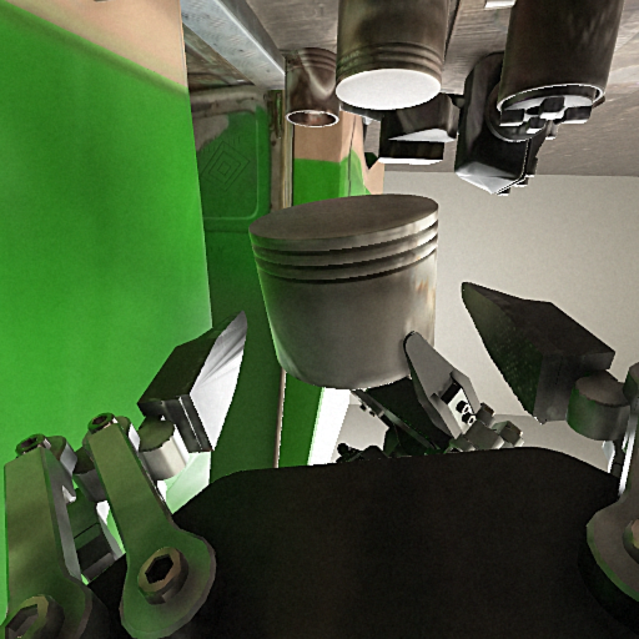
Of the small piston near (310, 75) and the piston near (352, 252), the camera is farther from the small piston.
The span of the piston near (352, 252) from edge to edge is 7 centimetres.
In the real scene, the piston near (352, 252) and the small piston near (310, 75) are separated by 30 centimetres, point to point.
